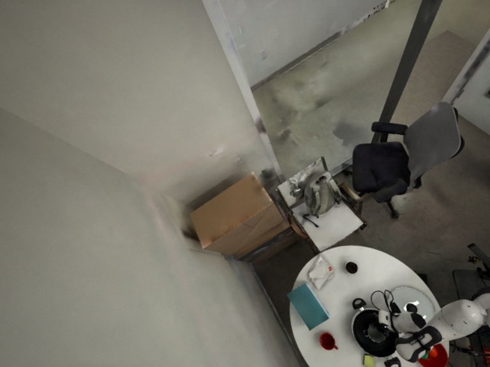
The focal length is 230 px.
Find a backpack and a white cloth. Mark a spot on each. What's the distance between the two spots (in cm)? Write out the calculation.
Backpack: at (320, 185), depth: about 165.5 cm
White cloth: at (316, 272), depth: about 160.0 cm
Gap in the image plane: about 60.9 cm
Depth gap = 165.5 - 160.0 = 5.5 cm
Total distance = sqrt(gap in the image plane^2 + depth gap^2) = sqrt(60.9^2 + 5.5^2) = 61.1 cm
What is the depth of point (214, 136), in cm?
132.1
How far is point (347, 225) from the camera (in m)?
1.85
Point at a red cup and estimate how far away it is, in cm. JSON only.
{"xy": [330, 340], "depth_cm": 147.2}
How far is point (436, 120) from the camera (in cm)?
158.4
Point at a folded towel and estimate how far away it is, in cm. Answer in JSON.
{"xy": [319, 281], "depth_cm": 158.6}
